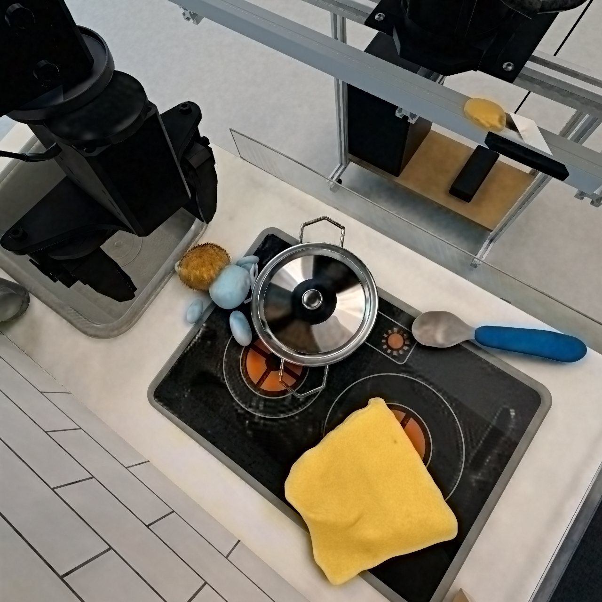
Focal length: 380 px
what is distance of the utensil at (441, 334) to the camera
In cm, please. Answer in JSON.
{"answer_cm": 31.3}
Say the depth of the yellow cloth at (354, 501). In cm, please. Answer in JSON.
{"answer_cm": 27.4}
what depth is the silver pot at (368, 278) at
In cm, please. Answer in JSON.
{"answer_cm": 30.4}
